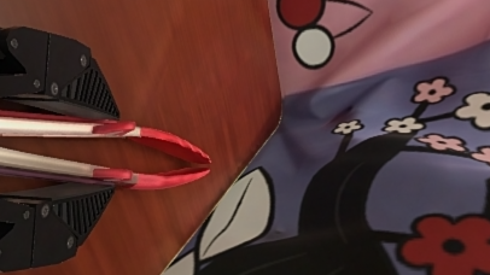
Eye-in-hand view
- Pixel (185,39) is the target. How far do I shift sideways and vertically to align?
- Right: 1.3 inches; up: 4.1 inches
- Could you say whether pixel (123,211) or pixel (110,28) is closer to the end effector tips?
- Pixel (123,211)
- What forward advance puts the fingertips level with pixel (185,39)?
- Roughly 4.3 inches
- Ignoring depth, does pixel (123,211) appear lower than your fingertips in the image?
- Yes
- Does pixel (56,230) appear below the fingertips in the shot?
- Yes
